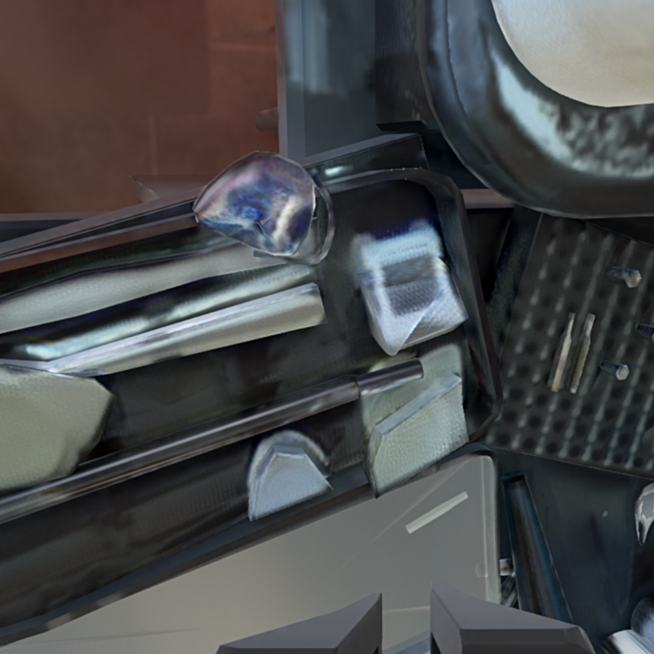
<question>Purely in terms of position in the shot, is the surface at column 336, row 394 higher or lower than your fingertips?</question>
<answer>higher</answer>
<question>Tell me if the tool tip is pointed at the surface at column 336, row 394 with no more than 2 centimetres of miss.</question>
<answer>nope</answer>
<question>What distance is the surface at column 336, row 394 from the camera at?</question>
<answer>20.7 centimetres</answer>
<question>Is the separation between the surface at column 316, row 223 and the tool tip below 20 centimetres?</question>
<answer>yep</answer>
